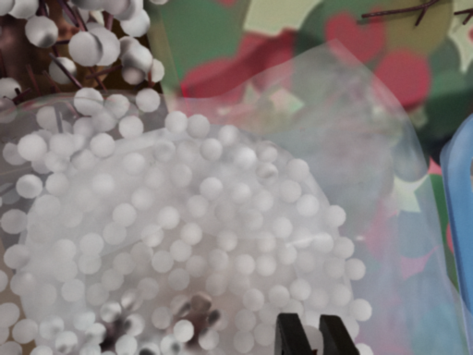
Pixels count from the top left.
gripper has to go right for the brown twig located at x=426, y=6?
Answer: yes
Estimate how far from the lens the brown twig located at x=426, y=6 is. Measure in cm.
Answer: 26.9cm
